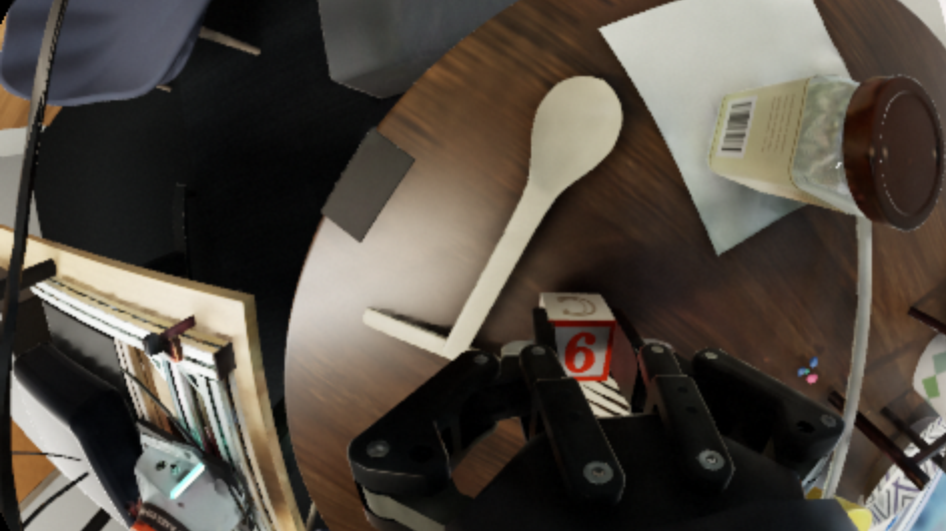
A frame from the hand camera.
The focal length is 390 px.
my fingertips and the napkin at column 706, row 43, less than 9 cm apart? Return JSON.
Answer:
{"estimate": false}
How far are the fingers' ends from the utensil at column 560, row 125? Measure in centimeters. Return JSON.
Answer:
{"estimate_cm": 9.0}
